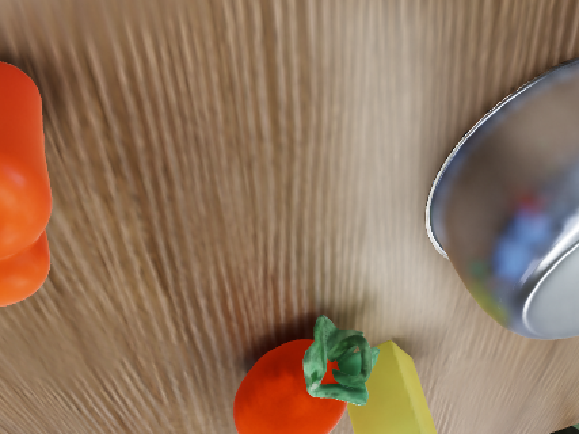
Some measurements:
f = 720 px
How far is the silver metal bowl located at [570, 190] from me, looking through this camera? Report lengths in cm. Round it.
Looks like 20 centimetres.

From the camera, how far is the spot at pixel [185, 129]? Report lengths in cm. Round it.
Roughly 20 centimetres.

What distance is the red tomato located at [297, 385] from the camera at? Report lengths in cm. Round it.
The red tomato located at [297, 385] sits about 28 centimetres away.

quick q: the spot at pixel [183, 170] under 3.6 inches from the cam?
Nope

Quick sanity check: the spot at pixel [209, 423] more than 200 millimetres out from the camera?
Yep

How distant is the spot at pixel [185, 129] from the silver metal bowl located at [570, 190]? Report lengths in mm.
114 millimetres

